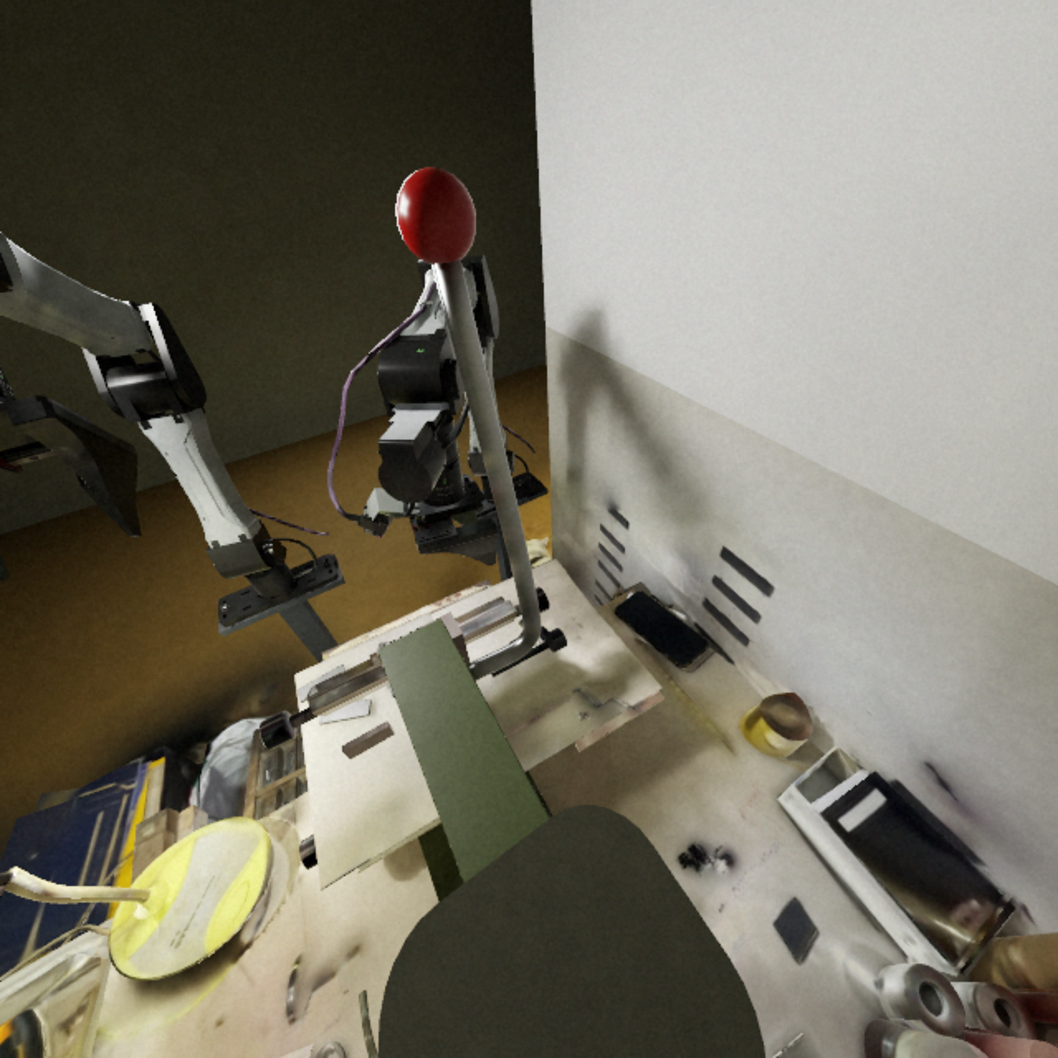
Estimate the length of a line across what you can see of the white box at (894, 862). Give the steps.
Physical size ~ 12.3 cm
Edge pixels: (861, 899), (930, 824)
Apparent size = sqrt((930 - 861)**2 + (899 - 824)**2) = 102 px
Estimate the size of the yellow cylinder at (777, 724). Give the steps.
Physical size ~ 10.0 cm
Edge pixels: (755, 747), (802, 701)
Apparent size = sqrt((802 - 755)**2 + (747 - 701)**2) = 66 px
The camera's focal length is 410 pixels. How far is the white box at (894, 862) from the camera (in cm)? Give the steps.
Distance from the camera = focal length * physical size / apparent size = 410 * 12.3 / 102 = 49.4 cm
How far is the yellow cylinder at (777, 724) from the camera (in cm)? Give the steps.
Distance from the camera = focal length * physical size / apparent size = 410 * 10.0 / 66 = 62.1 cm
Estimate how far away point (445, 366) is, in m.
0.43
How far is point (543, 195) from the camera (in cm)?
73.1
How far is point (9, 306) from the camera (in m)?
0.38
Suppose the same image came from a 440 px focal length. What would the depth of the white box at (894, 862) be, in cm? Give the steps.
Distance from the camera = focal length * physical size / apparent size = 440 * 12.3 / 102 = 53.1 cm
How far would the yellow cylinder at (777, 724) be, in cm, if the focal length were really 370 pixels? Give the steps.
Distance from the camera = focal length * physical size / apparent size = 370 * 10.0 / 66 = 56.1 cm
